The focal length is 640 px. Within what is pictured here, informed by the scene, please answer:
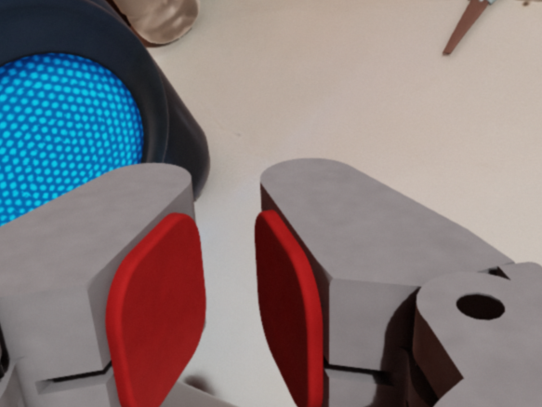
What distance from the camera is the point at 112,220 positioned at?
10.9cm

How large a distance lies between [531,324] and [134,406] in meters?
0.063

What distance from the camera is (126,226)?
0.107 metres

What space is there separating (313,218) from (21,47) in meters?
0.360

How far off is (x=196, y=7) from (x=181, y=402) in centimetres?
50.7

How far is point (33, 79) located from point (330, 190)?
353 mm

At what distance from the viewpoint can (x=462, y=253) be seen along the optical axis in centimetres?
9.5

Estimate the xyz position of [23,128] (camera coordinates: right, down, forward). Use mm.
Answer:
(-164, -49, 424)

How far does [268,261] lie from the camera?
0.376 ft

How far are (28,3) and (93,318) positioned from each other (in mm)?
375

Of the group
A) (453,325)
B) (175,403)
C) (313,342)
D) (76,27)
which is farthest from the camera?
(76,27)

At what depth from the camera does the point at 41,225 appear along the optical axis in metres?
0.108

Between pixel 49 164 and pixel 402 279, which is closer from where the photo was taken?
pixel 402 279

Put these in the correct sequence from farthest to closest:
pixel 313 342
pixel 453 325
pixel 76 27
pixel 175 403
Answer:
1. pixel 76 27
2. pixel 175 403
3. pixel 313 342
4. pixel 453 325

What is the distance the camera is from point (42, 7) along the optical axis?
42.1 centimetres

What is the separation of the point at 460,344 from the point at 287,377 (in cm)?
4.7

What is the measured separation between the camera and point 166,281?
0.111m

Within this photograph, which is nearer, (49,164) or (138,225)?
(138,225)

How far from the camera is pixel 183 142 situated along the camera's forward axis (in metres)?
0.567

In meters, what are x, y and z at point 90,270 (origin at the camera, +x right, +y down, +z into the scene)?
(-0.027, 0.010, 0.095)

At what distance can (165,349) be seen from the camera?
0.113m

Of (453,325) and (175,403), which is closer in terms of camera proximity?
(453,325)

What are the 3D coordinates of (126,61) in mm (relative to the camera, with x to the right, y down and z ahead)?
(-106, -105, 471)
